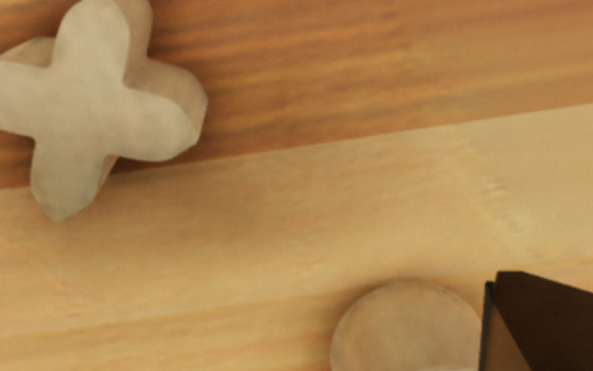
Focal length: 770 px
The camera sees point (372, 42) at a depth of 127 millimetres.
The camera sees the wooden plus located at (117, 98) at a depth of 103 millimetres.
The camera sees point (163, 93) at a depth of 105 millimetres.
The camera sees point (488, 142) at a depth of 133 millimetres.
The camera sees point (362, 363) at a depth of 124 millimetres.
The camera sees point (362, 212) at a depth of 136 millimetres.
